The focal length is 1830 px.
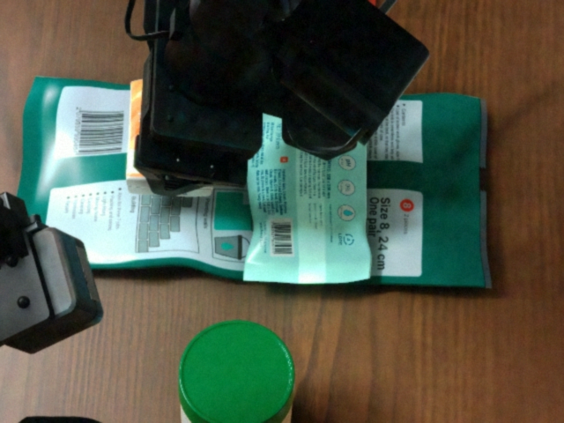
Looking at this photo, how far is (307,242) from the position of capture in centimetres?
114.1

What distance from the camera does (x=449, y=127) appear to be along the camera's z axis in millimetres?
1194

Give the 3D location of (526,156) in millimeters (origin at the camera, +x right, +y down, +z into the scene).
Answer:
(161, -36, 1208)

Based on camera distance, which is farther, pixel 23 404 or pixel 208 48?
pixel 23 404

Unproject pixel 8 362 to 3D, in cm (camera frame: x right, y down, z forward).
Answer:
(-16.9, 9.3, 113.0)

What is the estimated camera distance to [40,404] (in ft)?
3.67

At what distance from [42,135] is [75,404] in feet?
0.60

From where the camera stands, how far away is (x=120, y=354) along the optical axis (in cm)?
113.5

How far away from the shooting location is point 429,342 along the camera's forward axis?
1147 millimetres

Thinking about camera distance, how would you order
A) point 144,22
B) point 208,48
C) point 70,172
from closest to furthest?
point 208,48, point 144,22, point 70,172

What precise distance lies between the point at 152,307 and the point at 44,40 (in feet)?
0.68

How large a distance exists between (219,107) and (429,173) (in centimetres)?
18.5

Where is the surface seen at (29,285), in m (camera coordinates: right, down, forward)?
(-0.105, 0.031, 0.763)

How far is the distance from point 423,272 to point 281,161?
11.4cm

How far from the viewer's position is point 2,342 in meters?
0.76

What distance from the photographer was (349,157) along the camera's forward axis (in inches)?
45.79

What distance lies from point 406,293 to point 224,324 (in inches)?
6.10

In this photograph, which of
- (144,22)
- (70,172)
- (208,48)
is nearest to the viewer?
(208,48)

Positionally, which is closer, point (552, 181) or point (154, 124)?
point (154, 124)

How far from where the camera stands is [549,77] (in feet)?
4.05

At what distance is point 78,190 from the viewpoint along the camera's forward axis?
1172 millimetres
